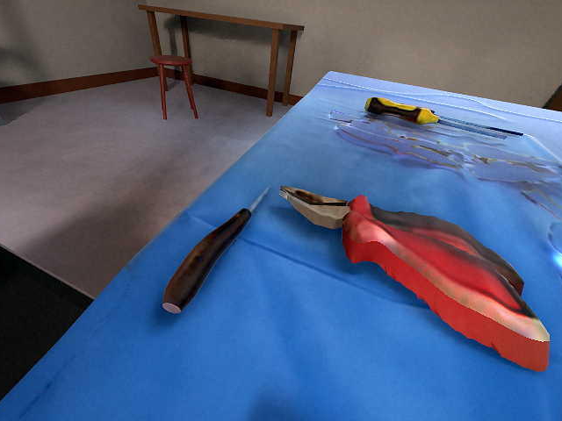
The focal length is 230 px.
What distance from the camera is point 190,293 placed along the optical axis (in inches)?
4.11

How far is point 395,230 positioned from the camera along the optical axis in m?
0.149

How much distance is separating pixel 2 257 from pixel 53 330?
273mm

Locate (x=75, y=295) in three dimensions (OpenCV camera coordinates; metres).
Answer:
(-0.445, 0.183, 0.472)

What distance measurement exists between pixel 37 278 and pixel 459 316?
738 mm

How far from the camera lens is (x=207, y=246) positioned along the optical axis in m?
0.121

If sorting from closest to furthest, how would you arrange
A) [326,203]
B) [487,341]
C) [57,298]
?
[487,341], [326,203], [57,298]

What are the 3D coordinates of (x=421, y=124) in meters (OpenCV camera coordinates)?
(0.227, -0.140, 0.381)

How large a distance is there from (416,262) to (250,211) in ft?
0.344

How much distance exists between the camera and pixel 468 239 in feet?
0.514

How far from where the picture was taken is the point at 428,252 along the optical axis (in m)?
0.138

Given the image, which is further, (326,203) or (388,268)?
(326,203)

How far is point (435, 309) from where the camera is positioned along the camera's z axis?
0.396 feet

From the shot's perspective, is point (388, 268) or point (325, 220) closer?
point (388, 268)

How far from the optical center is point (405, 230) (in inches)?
6.13

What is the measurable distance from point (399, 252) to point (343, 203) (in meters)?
0.051

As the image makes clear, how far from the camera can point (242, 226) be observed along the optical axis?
145 millimetres

